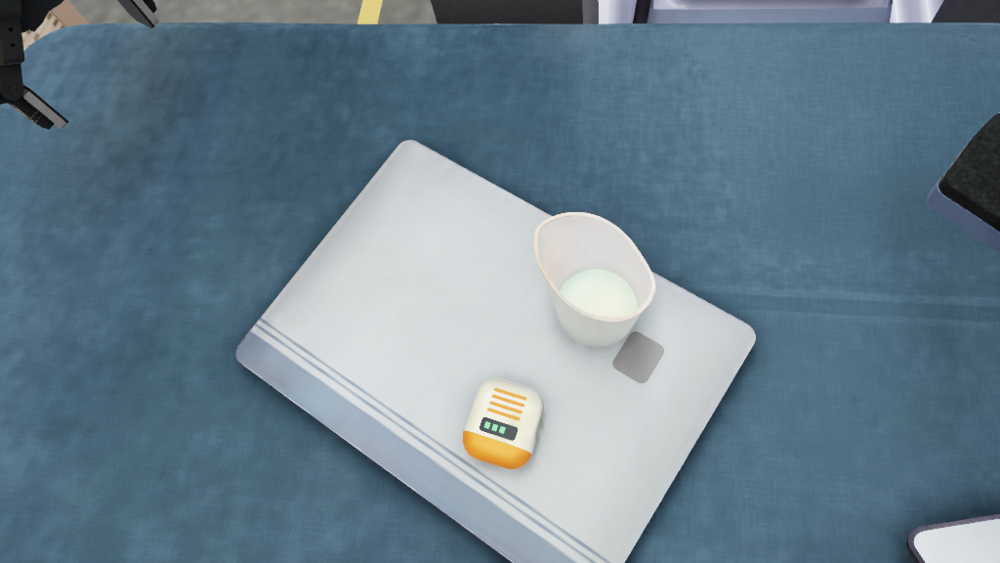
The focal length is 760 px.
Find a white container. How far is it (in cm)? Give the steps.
Location: (614, 277)
Opposite edges: (573, 212), (622, 338)
Size in the image = √((622 - 573)² + (338 - 212)²) = 135 px
Real size ≈ 8.6 cm
Distance = focal length · real size / size in the image = 760 · 8.6 / 135 = 48.4 cm
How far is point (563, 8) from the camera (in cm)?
68.3
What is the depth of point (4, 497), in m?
0.536
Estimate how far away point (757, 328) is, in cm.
51.2
